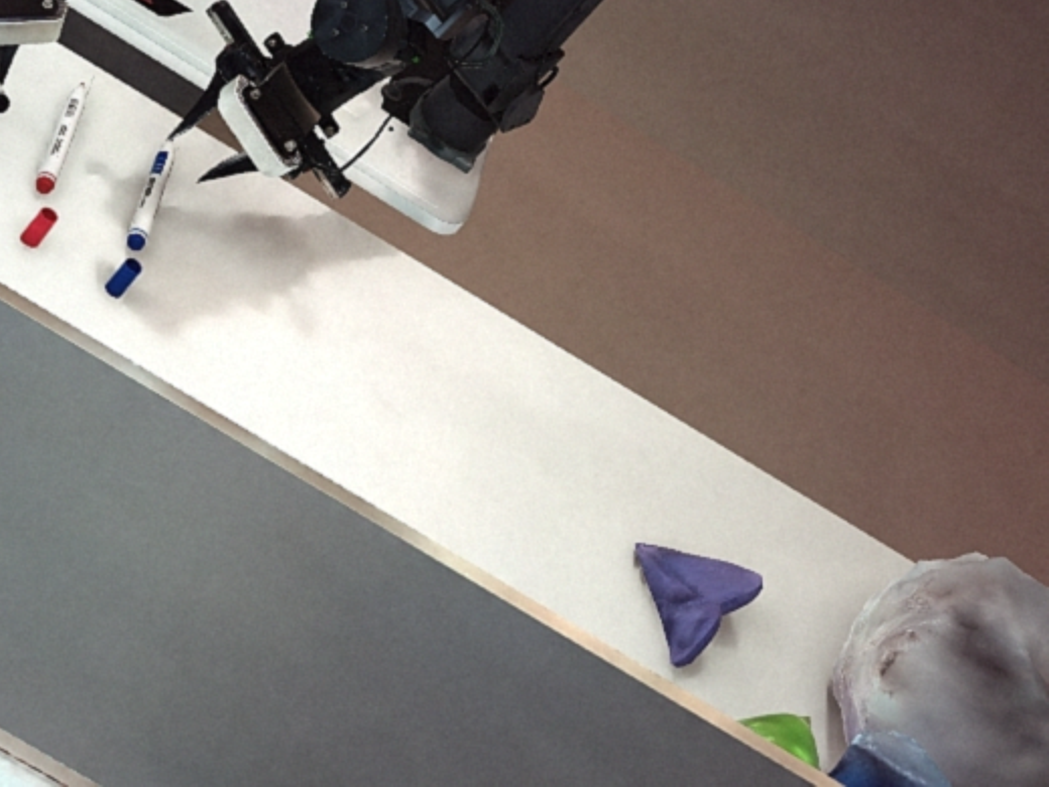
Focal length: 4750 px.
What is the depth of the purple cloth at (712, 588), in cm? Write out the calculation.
Physical span ~ 8.2 cm
Endpoints: (655, 606), (758, 574)
Apparent span = sqrt((758 - 655)**2 + (606 - 574)**2) = 108 px
Distance from the camera = focal length * physical span / apparent span = 4750 * 8.2 / 108 = 360.6 cm
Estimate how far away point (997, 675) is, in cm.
358.5
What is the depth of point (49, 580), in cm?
307.5
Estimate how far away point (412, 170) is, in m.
3.828
